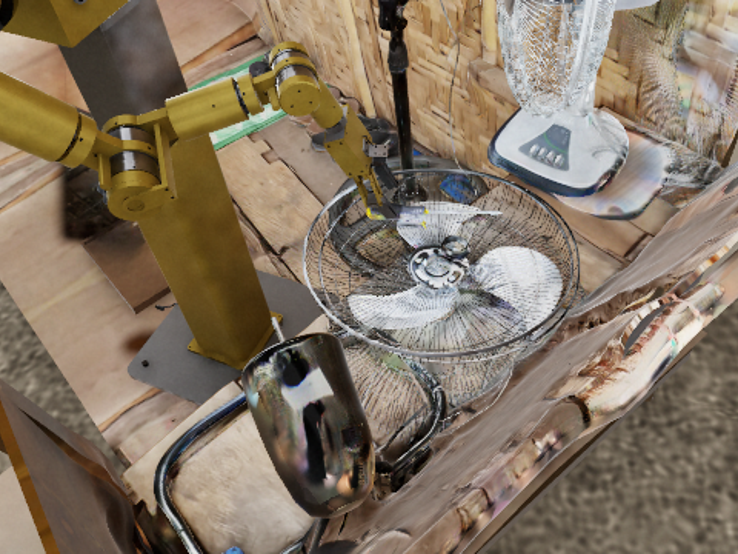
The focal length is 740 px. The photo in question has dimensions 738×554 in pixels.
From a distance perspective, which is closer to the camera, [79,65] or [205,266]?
[79,65]

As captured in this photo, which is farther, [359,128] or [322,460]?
[359,128]

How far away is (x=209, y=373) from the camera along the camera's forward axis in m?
1.984

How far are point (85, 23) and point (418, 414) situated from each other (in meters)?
0.827

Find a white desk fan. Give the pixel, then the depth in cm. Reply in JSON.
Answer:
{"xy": [548, 154], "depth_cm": 156.6}

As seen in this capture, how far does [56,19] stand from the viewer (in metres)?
1.130

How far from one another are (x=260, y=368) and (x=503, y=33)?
0.858 m

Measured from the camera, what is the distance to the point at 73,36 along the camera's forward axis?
1.160 meters

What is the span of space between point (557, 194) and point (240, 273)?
2.562 feet

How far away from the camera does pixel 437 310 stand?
1289 mm

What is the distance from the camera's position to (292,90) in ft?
3.484

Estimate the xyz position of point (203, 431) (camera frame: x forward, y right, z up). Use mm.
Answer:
(1256, -277, -260)

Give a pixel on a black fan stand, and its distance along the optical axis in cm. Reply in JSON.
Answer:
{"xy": [400, 63], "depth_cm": 184.7}

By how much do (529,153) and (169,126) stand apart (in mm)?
789

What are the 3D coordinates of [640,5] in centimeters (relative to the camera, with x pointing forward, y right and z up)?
(134.0, 49.9, 49.9)

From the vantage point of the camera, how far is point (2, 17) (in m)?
1.063

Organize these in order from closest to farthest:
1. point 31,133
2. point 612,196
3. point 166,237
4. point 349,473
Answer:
point 349,473
point 31,133
point 612,196
point 166,237

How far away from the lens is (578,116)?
1.567m

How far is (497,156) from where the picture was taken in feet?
5.275
